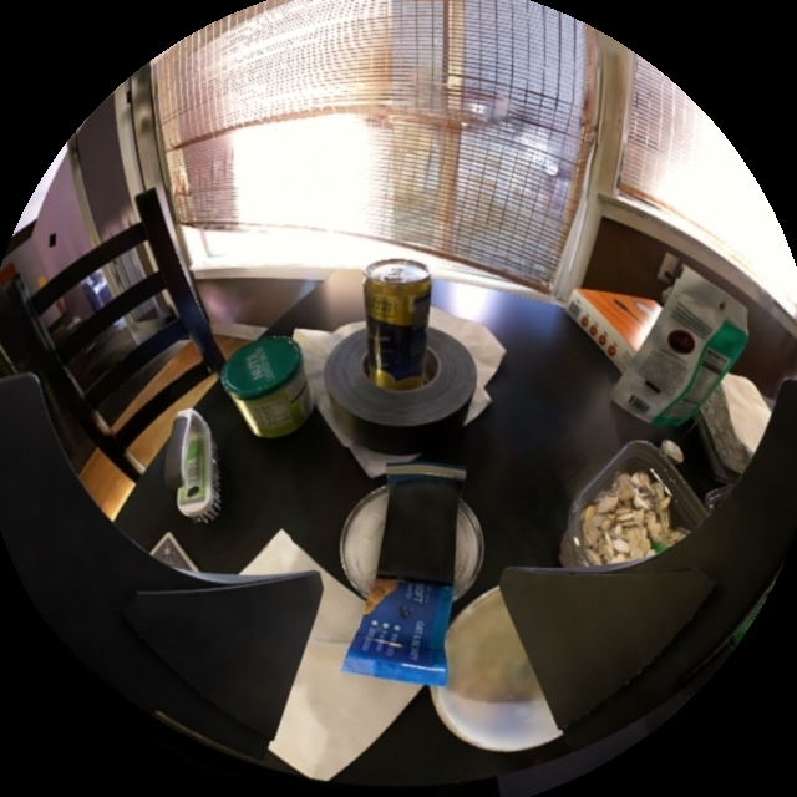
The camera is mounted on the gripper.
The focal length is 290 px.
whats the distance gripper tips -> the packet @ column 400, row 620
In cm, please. Estimated at 4.2cm.
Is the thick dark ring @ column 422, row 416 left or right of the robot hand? Right, judging by the image.
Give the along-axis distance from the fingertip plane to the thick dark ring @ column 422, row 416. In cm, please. Estimated 15.2cm.
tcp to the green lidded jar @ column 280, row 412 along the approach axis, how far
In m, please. 0.171m forward.
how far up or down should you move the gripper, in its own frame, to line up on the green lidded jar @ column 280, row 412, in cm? The gripper should go 2.2cm up.
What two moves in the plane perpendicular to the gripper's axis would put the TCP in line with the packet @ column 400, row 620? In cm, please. It's 0.5cm left and 4.1cm down.
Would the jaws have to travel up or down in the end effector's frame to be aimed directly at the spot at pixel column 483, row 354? Move up.
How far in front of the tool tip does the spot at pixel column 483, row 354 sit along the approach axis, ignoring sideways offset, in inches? That'd be 11.2in.
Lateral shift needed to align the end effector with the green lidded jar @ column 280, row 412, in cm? Around 11.8cm left.
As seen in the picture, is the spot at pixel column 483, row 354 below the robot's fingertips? No.
